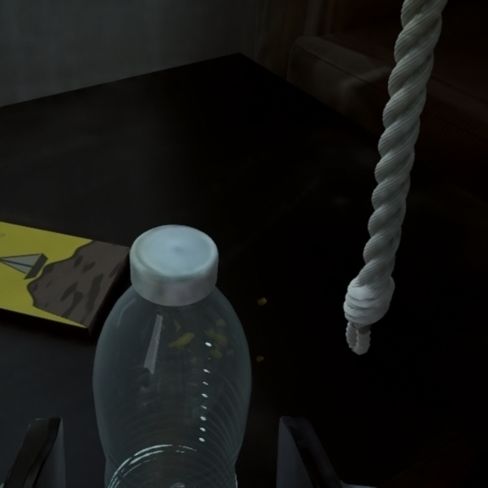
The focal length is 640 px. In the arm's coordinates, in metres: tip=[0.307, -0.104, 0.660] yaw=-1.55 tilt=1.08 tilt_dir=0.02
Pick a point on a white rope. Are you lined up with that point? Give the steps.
White rope: at (398, 149)
Going straight down, the gripper lands: below the image
Gap right in the image ≈ 0.078 m
Gap up in the image ≈ 0.097 m
Image right, in the arm's axes = (cos(yaw), sin(yaw)) = (cos(-1.55), sin(-1.55)) = (0.021, -1.000)
Image up, in the arm's axes = (-sin(yaw), cos(yaw)) = (1.000, 0.021)
Move = gap right × image right + gap up × image up = 0.078 × (0.021, -1.000) + 0.097 × (1.000, 0.021) = (0.099, -0.076) m
New position = tip + move = (0.307, -0.104) + (0.099, -0.076) = (0.406, -0.180) m
Distance to move = √(0.099² + (-0.076)²) = 0.125 m
Lined up (within 0.02 m)? 0.125 ≥ 0.02, so no
